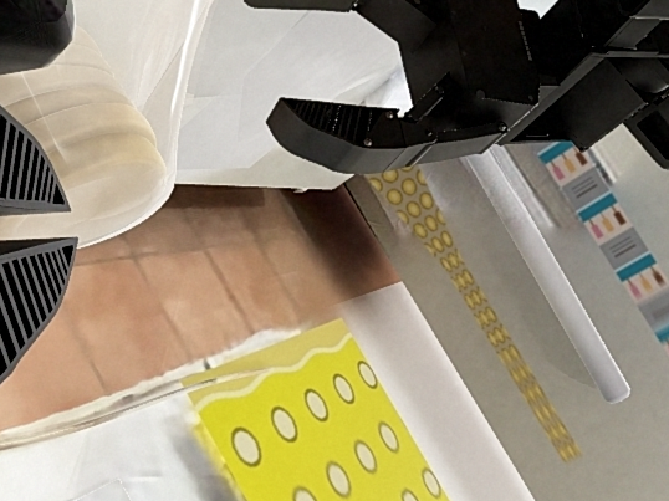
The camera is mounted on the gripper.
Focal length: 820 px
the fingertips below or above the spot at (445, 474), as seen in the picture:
Above.
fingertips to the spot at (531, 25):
35.1 centimetres.
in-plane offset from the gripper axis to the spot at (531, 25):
Right 13.8 centimetres and up 10.1 centimetres.
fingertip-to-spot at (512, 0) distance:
34.4 centimetres.
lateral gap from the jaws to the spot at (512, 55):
Right 12.7 centimetres.
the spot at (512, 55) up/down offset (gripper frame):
Up 8.1 centimetres.
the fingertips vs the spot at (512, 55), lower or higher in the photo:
Lower.
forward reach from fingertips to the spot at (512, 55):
28.1 centimetres.
